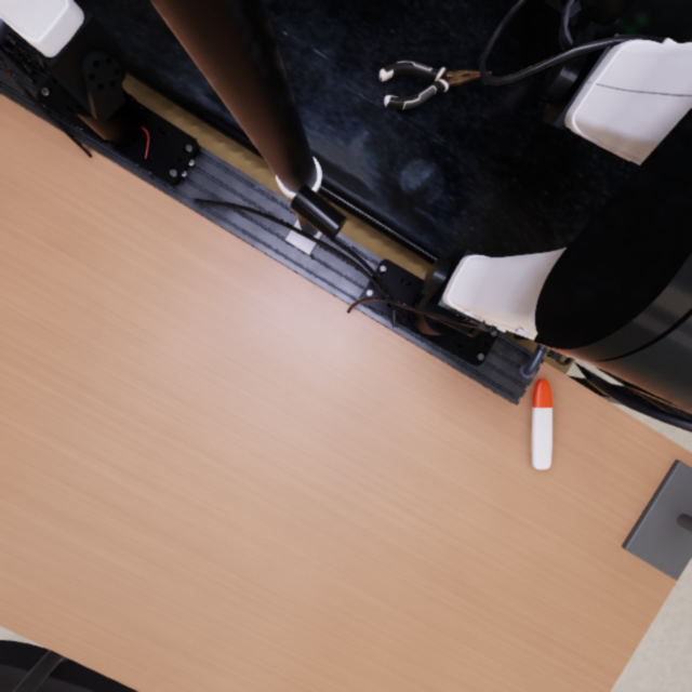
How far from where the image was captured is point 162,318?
0.502 m

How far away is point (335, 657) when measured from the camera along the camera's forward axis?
543 millimetres

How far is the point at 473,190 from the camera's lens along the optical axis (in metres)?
0.501

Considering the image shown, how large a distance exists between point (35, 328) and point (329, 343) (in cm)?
42.2

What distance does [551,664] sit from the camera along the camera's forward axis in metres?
0.567

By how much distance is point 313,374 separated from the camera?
519mm

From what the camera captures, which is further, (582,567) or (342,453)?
(582,567)

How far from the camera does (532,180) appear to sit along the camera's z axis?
19.91 inches

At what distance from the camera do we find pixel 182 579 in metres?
0.522

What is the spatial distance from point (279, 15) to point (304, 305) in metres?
0.398

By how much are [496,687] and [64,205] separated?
99.9 cm

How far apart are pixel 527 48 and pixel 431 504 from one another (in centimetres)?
69.4

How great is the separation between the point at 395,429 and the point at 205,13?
50.2cm

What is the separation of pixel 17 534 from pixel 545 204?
91.7 cm

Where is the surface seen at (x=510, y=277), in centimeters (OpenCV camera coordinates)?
(11.5, -4.8, 23.8)

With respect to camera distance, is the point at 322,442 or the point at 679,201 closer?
the point at 679,201

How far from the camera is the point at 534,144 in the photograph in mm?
503

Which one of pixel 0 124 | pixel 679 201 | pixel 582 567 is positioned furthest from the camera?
pixel 582 567

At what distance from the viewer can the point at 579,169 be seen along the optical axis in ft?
1.671

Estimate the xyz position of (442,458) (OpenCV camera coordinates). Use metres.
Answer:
(0.152, 0.177, 0.538)

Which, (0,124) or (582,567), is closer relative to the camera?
(0,124)

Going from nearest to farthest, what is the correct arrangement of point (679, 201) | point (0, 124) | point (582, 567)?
1. point (679, 201)
2. point (0, 124)
3. point (582, 567)

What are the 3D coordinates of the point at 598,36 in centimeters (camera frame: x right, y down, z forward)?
(19.6, -24.0, 26.6)
